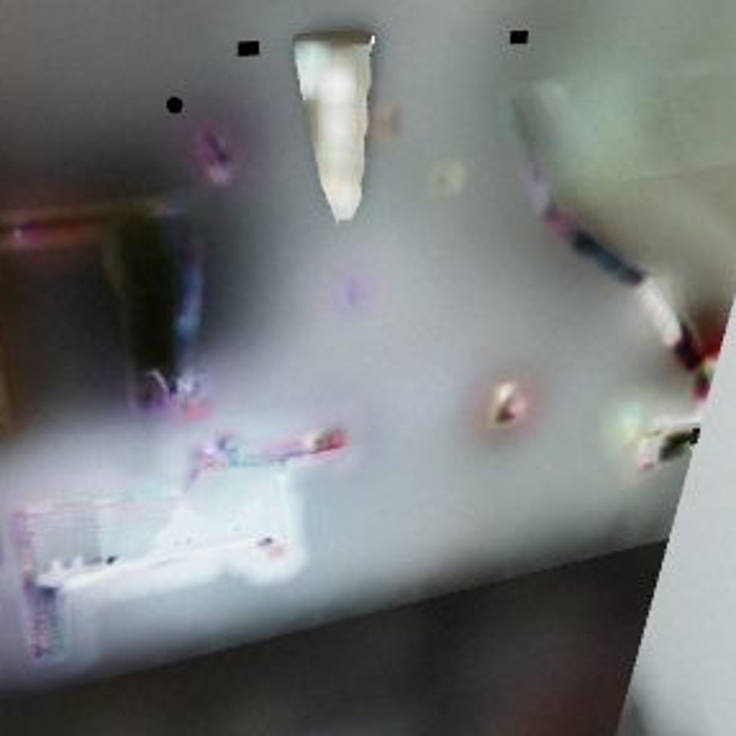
camera range gap the surface at (550, 693) over the white tapered wedge at (339, 70): 491 mm.
nearer to lens (the surface at (309, 108) / the surface at (462, 721)): The surface at (309, 108).
the surface at (516, 714) observed depth: 1242 mm.
